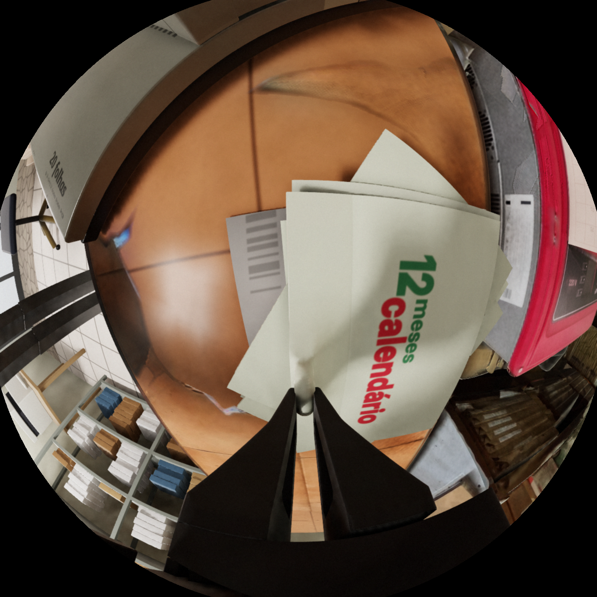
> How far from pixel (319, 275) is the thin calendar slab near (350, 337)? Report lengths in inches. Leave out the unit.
1.6
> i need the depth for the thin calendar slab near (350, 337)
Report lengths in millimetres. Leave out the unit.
115
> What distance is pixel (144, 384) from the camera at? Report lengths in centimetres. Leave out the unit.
21.1
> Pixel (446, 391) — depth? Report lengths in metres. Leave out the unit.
0.140
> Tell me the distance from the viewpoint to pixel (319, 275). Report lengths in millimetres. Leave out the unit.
102
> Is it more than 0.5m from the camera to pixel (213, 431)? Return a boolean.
false
